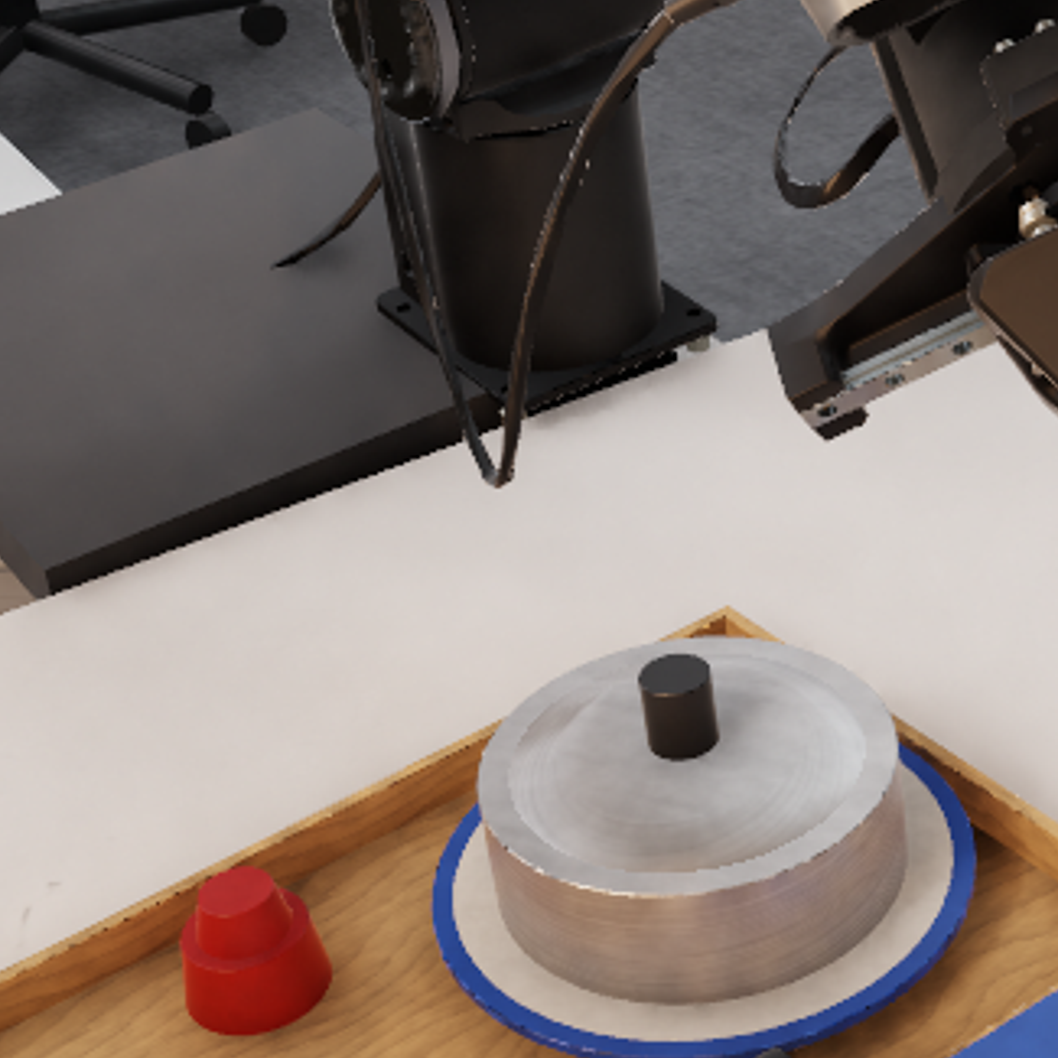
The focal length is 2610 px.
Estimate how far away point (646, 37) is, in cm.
48.4
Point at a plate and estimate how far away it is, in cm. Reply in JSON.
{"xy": [919, 942], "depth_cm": 56.2}
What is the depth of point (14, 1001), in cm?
59.0
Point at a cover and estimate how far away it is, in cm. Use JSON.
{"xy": [603, 782], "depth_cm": 56.7}
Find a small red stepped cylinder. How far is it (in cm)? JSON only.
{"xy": [232, 945], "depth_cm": 57.6}
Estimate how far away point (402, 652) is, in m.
0.713
